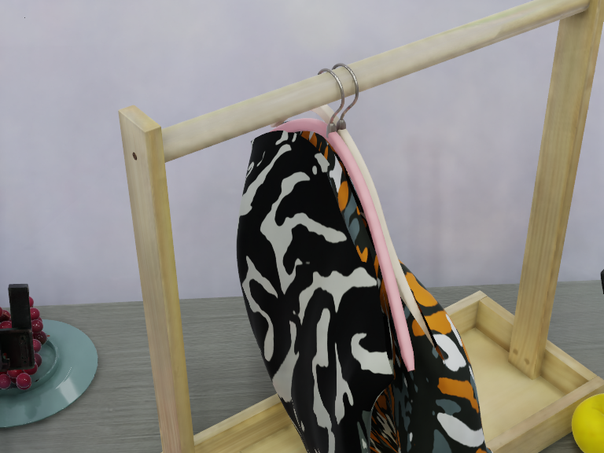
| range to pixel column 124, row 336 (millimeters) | 1569 |
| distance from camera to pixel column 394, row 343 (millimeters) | 967 |
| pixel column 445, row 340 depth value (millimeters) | 933 |
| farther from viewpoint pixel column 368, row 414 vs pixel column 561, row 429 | pixel column 561, row 429 |
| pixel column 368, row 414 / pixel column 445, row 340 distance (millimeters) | 96 |
